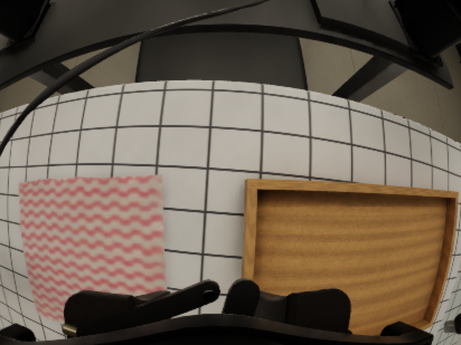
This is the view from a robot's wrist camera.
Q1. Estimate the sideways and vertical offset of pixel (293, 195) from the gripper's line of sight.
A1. Right: 3.0 inches, then up: 3.0 inches.

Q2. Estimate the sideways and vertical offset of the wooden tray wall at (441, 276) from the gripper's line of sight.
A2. Right: 12.3 inches, then down: 1.1 inches.

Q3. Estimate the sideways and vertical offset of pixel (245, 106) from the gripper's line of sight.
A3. Right: 1.4 inches, then up: 6.4 inches.

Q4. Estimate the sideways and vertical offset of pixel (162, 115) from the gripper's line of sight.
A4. Left: 1.7 inches, then up: 6.2 inches.

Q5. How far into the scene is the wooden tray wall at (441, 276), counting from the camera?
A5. 6.2 inches.

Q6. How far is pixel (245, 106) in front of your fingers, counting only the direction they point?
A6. 1.9 inches.

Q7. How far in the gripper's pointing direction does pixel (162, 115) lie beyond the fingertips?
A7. 2.3 inches.

